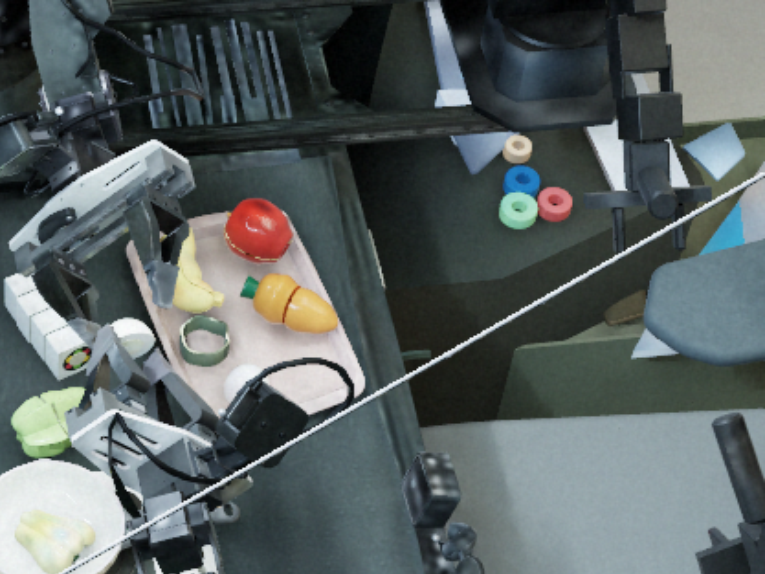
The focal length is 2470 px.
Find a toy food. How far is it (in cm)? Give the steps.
Location: (39, 538)
Edge pixels: (29, 511), (76, 559)
Apparent span = sqrt((76 - 29)^2 + (559 - 511)^2) = 67 px
Actual span ≈ 5.2 cm
Depth = focal length * actual span / apparent span = 2470 * 5.2 / 67 = 191.7 cm
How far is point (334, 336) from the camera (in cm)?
209.6
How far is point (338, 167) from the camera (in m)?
2.22
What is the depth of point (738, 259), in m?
2.40
